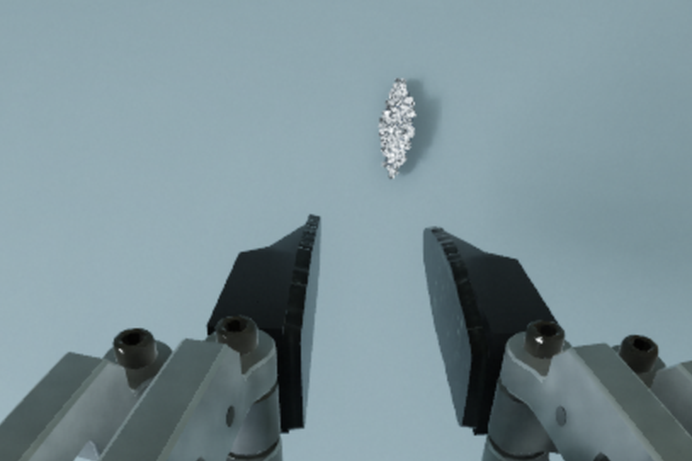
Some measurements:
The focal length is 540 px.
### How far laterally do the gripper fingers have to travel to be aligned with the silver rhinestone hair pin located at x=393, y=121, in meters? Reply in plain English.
Centering the tool tip on the silver rhinestone hair pin located at x=393, y=121 calls for a sideways translation of 0.011 meters to the right.

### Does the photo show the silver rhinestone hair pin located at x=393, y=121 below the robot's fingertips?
No.

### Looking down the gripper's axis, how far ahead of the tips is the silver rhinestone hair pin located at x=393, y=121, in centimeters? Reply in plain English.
Projected onto the approach axis, the distance from the fingertips to the silver rhinestone hair pin located at x=393, y=121 comes to 8.5 centimeters.

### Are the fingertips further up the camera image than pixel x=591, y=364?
Yes.

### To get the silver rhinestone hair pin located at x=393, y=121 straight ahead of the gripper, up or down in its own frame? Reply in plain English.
In the gripper frame, pointing straight at the silver rhinestone hair pin located at x=393, y=121 requires the gripper to move up.

